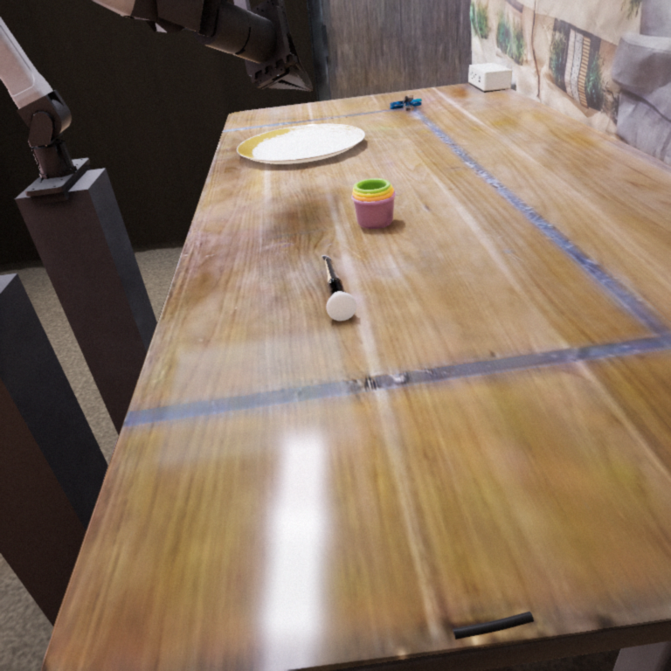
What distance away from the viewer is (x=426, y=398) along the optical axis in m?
0.455

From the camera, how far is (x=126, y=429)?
46.2 centimetres

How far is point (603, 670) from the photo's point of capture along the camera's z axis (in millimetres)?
1059

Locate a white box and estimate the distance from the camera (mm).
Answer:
(501, 79), 1390 mm

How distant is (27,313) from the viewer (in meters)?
0.772

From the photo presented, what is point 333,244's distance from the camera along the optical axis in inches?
28.69

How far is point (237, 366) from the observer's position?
0.521m

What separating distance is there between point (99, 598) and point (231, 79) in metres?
2.623

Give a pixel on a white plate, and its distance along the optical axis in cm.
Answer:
[288,150], 112.3 cm

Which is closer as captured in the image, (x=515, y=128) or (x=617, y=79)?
(x=617, y=79)

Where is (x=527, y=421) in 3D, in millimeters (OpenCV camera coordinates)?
(147, 66, 422)

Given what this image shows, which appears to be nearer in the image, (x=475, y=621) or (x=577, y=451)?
(x=475, y=621)

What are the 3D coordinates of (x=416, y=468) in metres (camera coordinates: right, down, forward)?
(0.058, 0.095, 0.394)

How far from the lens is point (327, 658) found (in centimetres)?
29.2

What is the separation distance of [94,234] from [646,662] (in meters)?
1.097

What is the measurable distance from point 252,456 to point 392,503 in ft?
0.379

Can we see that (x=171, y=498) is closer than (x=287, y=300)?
Yes

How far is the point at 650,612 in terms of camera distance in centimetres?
29.4

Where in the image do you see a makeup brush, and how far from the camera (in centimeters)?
(339,303), 55.7 centimeters

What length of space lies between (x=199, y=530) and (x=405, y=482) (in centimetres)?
14.4
